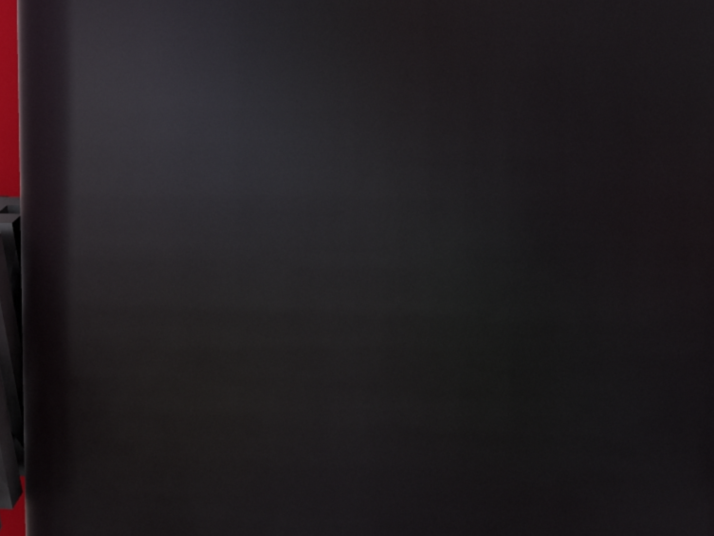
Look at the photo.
the point at (209, 496) distance from viewpoint: 64 mm
the point at (420, 262) distance from viewpoint: 62 mm
the point at (97, 310) distance from viewpoint: 63 mm
the point at (10, 204) distance from viewpoint: 69 mm
the point at (608, 255) distance from viewpoint: 62 mm
the point at (0, 64) distance from viewpoint: 101 mm
measured depth of the point at (659, 233): 62 mm
